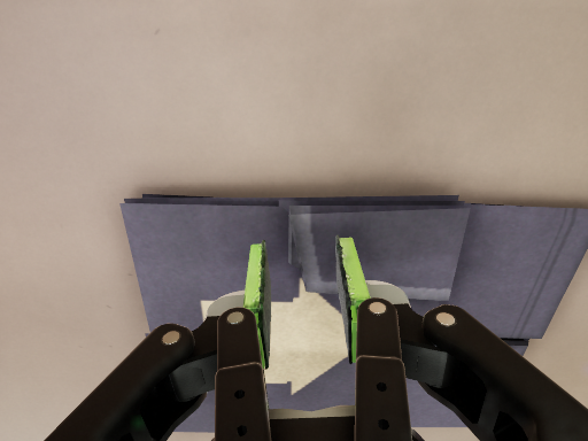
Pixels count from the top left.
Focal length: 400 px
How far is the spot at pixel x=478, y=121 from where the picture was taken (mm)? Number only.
169

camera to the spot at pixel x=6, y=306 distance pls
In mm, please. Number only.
220

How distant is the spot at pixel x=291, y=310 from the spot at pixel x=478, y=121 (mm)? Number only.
122

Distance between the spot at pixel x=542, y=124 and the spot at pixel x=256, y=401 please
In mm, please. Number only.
163

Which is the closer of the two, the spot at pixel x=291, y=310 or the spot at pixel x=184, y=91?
spot at pixel x=184, y=91

